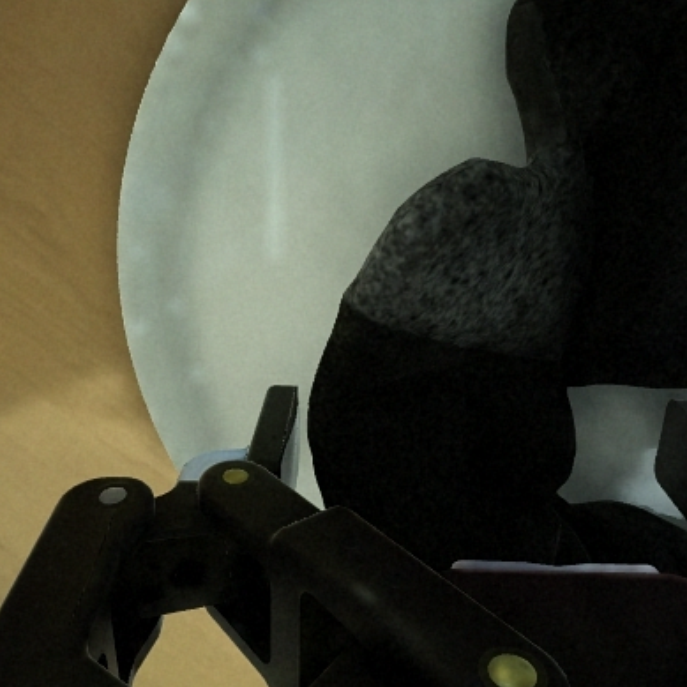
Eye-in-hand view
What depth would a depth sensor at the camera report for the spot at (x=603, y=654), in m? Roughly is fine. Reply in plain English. The camera is 0.08 metres from the spot at (x=603, y=654).
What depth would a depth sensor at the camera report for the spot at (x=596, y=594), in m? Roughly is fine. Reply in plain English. The camera is 0.09 metres from the spot at (x=596, y=594).
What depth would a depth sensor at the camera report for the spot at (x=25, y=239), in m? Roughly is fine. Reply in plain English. The camera is 0.23 metres from the spot at (x=25, y=239).
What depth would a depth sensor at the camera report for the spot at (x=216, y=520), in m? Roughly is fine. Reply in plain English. The camera is 0.11 metres from the spot at (x=216, y=520).
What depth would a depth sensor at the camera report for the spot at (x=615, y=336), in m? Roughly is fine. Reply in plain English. The camera is 0.15 metres from the spot at (x=615, y=336).
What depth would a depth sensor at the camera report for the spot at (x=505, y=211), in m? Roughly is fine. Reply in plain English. The camera is 0.11 metres from the spot at (x=505, y=211).
